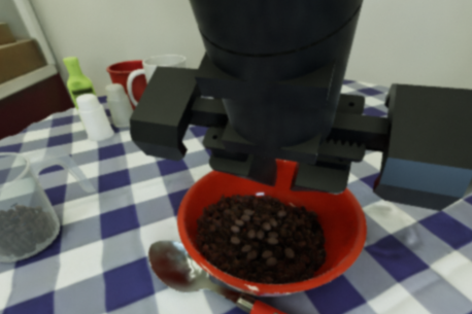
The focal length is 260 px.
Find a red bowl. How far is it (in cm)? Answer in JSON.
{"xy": [337, 225], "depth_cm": 24.6}
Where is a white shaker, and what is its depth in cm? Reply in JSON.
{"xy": [91, 114], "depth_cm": 42.5}
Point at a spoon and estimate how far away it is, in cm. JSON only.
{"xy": [172, 267], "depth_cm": 24.2}
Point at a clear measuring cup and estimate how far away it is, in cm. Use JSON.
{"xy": [10, 185], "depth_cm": 22.0}
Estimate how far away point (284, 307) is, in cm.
21.8
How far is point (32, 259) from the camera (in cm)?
26.4
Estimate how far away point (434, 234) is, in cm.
27.3
